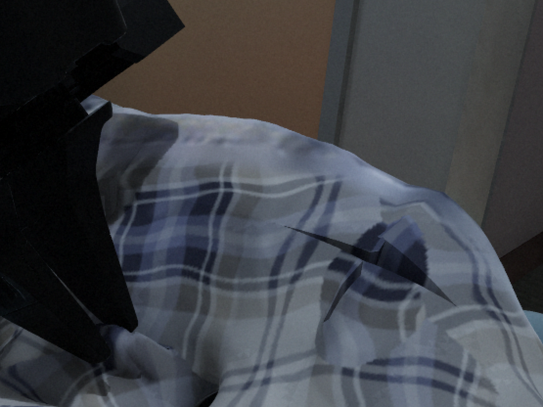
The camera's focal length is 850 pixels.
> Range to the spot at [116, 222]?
33.2cm
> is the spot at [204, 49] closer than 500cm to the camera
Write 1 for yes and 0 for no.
1
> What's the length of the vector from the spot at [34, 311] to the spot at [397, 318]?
11.9cm
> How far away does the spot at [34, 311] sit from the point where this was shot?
27.2cm
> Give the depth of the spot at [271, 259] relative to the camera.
29.6cm
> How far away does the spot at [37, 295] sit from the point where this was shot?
26.4cm
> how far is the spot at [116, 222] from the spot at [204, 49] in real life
191.3cm
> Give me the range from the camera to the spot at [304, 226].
30.3cm
